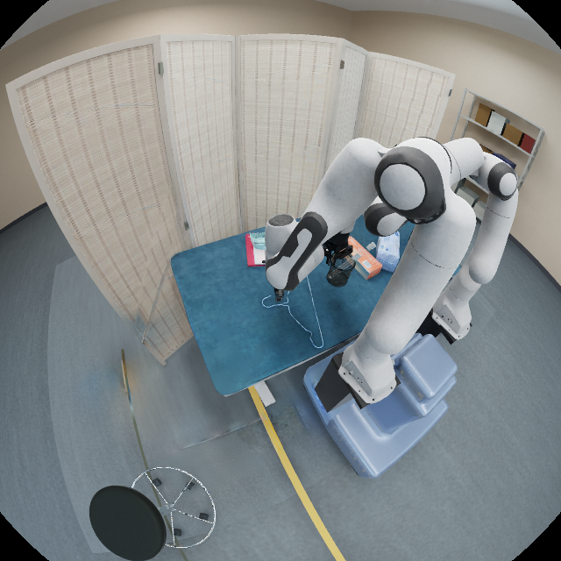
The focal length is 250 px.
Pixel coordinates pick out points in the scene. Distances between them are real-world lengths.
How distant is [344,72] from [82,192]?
1.190 meters

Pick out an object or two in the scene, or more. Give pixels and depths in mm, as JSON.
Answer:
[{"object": "round stool", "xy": [123, 508], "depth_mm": 498}]

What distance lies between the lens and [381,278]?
1082mm

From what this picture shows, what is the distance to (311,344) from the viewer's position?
0.866m

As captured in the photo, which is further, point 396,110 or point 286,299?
point 396,110

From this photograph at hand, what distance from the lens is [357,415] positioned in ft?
3.538

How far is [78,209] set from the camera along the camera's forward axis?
62.7cm

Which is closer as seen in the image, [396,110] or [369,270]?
[369,270]

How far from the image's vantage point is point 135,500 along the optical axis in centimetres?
53.3

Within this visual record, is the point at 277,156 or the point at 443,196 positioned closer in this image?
the point at 443,196

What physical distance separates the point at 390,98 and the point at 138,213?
147.6 centimetres

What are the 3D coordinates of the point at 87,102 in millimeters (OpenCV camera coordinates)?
(-572, -528, 447)

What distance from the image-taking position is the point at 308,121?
3.406 feet

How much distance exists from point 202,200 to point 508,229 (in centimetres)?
127.5

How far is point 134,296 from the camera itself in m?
1.041

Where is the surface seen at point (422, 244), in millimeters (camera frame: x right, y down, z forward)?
(242, -62, 376)

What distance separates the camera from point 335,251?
802 millimetres

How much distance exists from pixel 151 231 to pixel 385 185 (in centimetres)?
94.1
